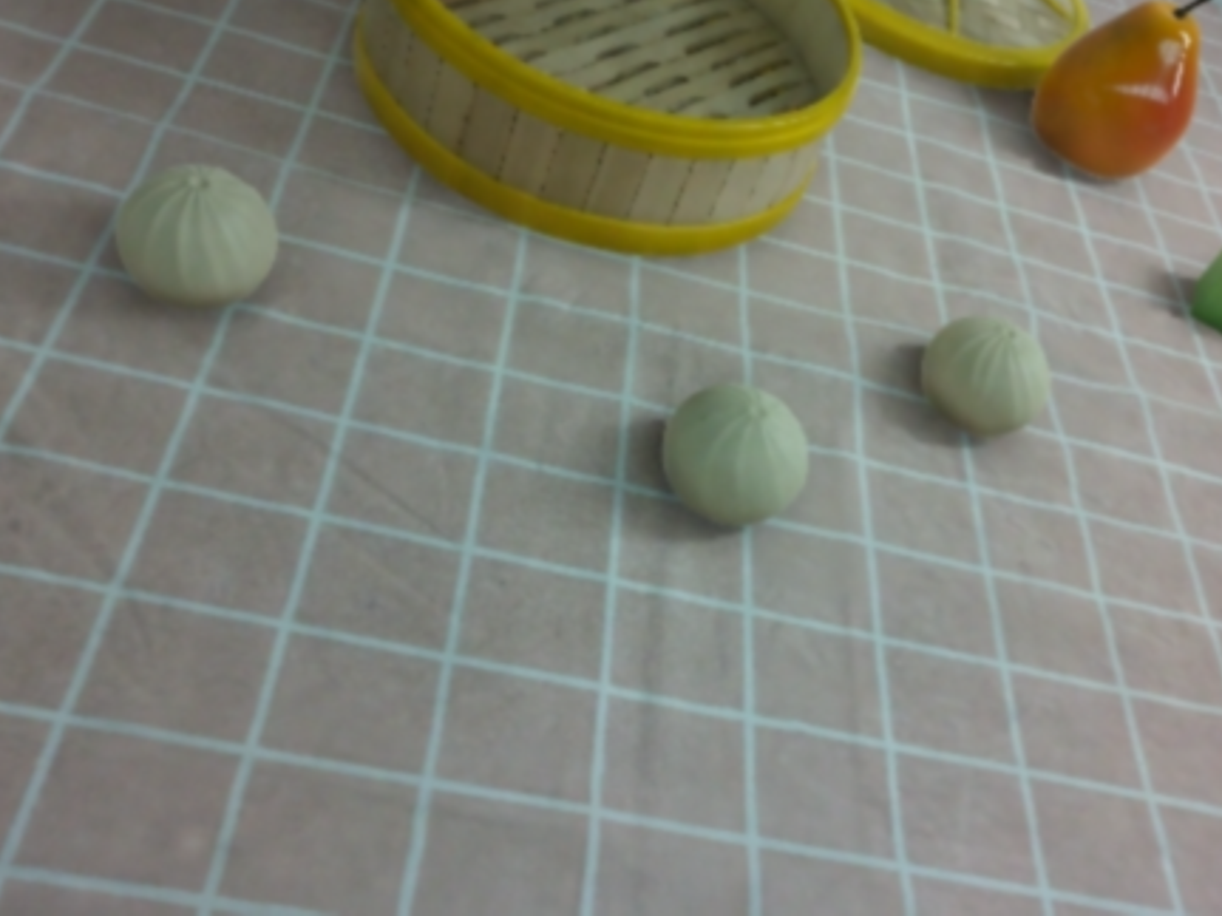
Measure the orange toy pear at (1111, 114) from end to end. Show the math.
Real size: about 8.8 cm
Edges: (1102, 178), (1128, 9)
Size in the image = sqrt((1128 - 1102)^2 + (178 - 9)^2) = 171 px
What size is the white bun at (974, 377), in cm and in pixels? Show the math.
Real size: about 5.1 cm
Edges: (922, 377), (1051, 377)
Size in the image = 1051 - 922 = 129 px
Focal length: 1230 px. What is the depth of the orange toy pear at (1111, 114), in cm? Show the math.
Depth = focal length * real size / size in the image = 1230 * 8.8 / 171 = 63.3 cm
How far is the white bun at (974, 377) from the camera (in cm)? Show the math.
Depth = focal length * real size / size in the image = 1230 * 5.1 / 129 = 48.6 cm
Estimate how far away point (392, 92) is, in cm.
50.5
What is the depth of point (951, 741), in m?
0.400
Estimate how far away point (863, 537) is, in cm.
44.6
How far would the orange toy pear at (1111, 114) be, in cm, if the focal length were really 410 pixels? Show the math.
Depth = focal length * real size / size in the image = 410 * 8.8 / 171 = 21.1 cm
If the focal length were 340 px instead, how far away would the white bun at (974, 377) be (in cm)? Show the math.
Depth = focal length * real size / size in the image = 340 * 5.1 / 129 = 13.4 cm
